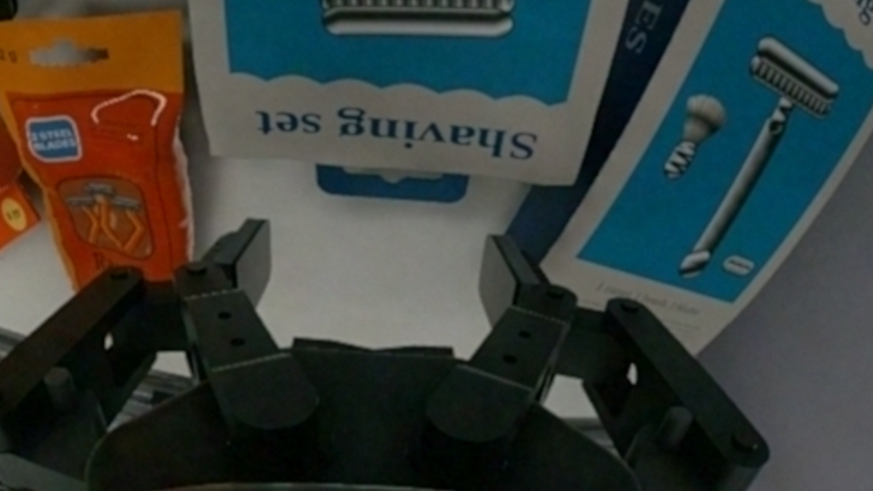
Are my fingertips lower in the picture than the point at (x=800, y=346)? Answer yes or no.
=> No
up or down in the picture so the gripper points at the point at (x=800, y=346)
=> Down
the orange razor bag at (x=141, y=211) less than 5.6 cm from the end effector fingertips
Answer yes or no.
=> No
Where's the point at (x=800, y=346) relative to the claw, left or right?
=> Right
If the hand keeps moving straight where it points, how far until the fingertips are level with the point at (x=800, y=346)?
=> Around 2.9 cm
